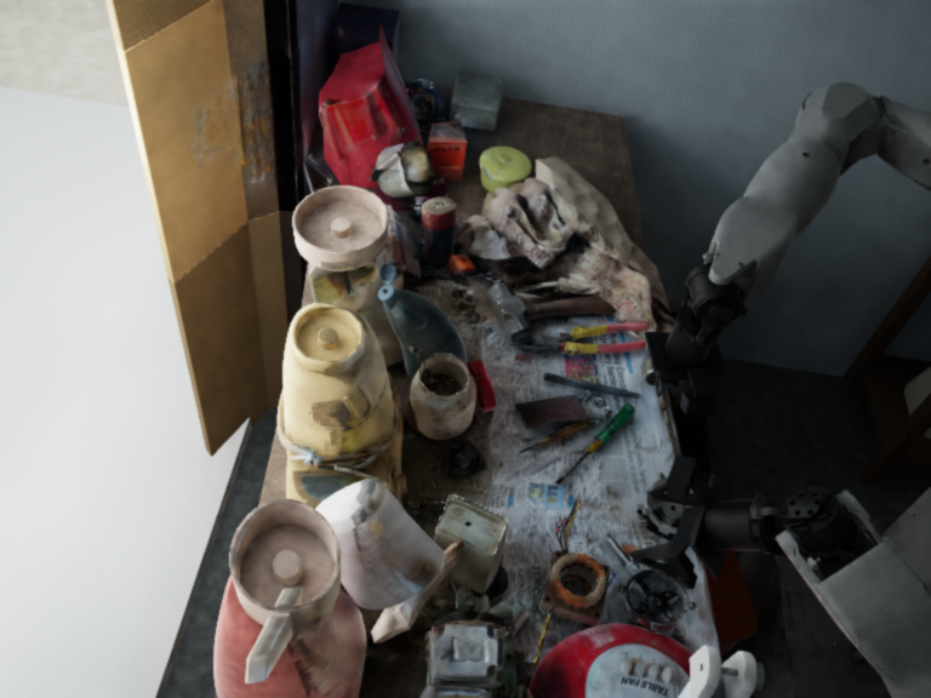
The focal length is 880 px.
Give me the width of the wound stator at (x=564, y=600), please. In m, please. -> 0.07 m
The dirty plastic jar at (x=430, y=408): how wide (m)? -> 0.10 m
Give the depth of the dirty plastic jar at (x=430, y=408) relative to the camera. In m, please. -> 1.20 m
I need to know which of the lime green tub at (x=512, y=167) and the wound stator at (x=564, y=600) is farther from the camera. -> The lime green tub
